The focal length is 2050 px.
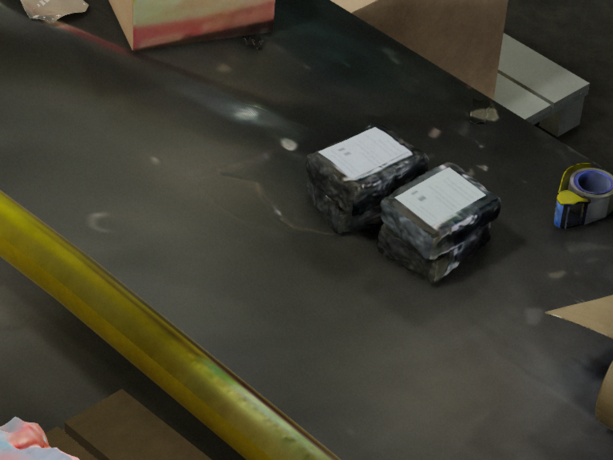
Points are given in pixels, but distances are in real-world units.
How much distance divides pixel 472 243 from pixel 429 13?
120.0cm

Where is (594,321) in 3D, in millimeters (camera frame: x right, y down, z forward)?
(469, 149, 3336)

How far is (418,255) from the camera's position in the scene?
3.61 m

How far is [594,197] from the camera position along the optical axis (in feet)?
12.37

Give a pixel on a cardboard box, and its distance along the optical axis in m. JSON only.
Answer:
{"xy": [591, 315], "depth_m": 3.365}

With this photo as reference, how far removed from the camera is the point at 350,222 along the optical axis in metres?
3.71

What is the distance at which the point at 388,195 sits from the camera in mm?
3695

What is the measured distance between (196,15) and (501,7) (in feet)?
3.54

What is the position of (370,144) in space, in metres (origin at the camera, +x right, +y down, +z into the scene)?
(0.117, -0.156, 3.730)

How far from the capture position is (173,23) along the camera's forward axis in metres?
4.13

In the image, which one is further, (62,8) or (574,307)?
(62,8)

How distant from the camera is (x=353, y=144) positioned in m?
3.72

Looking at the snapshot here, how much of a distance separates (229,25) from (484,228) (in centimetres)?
79.9

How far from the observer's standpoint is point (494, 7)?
16.181ft

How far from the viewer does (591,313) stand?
11.071ft

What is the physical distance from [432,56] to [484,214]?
50.41 inches

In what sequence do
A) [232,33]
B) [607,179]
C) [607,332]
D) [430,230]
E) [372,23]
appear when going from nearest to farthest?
[607,332]
[430,230]
[607,179]
[232,33]
[372,23]

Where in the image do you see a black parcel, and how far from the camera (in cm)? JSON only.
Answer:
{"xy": [444, 193], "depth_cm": 363.5}

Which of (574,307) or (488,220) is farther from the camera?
(488,220)
